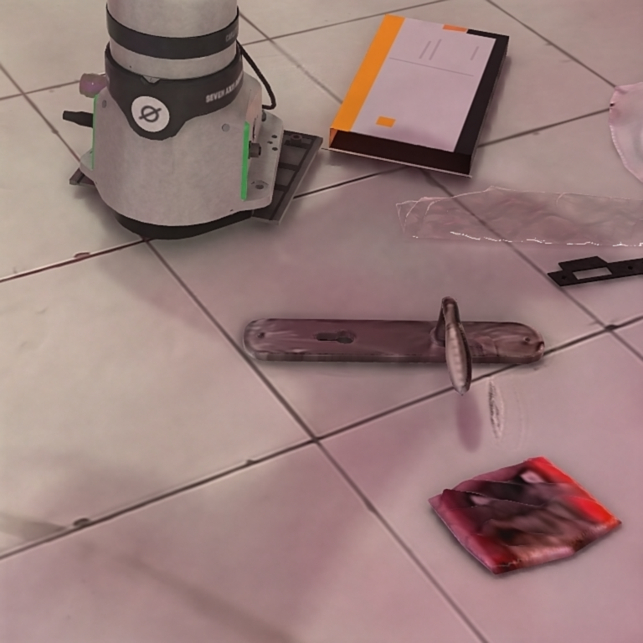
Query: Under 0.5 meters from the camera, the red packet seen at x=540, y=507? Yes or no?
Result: no
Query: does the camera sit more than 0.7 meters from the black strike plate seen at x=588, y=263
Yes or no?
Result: yes
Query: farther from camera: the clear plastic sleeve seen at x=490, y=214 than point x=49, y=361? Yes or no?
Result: yes
